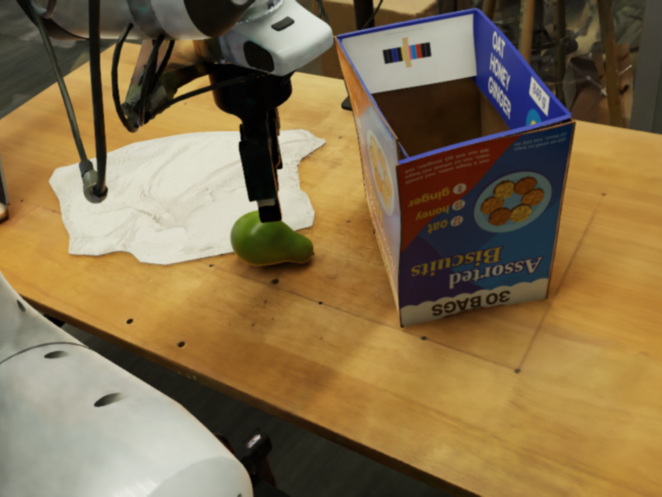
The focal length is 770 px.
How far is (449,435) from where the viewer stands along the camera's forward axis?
2.356 ft

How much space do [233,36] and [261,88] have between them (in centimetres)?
6.3

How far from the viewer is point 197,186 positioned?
1066 millimetres

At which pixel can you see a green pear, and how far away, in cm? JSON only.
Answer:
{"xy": [258, 247], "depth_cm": 89.1}

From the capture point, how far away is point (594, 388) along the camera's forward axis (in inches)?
29.05

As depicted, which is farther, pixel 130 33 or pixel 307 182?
pixel 307 182

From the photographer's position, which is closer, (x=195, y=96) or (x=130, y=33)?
(x=130, y=33)

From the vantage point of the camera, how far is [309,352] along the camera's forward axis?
0.818 m

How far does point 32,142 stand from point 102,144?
0.952m

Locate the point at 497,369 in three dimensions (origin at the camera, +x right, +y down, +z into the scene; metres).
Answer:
(0.164, 0.119, 0.770)

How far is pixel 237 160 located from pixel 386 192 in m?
0.376

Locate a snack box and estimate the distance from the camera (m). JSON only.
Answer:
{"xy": [446, 132], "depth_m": 0.961}

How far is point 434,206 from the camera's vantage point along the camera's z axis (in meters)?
0.715

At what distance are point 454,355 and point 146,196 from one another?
19.81 inches

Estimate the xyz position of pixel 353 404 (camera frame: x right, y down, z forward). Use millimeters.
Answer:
(22, 153, 758)

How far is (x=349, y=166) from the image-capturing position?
1.069m

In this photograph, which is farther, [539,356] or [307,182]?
[307,182]

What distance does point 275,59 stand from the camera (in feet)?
2.056

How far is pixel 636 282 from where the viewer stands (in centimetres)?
83.5
